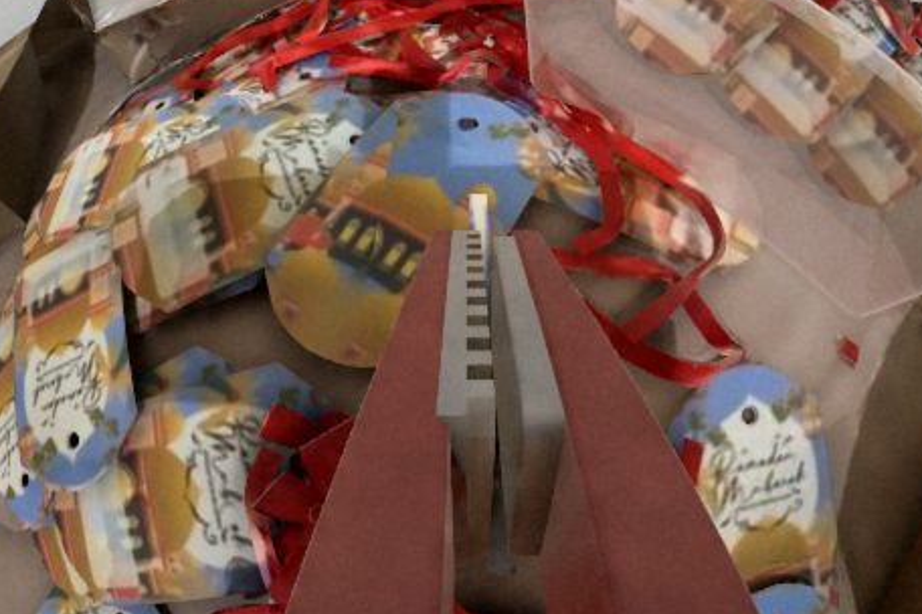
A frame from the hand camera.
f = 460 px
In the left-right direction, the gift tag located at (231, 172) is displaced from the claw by 7.9 centimeters left.
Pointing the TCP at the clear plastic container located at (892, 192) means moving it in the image up.
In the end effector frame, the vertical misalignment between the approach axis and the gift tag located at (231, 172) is 0.9 centimeters up.
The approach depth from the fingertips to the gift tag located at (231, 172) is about 7.1 centimeters.
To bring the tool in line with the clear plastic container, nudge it right.
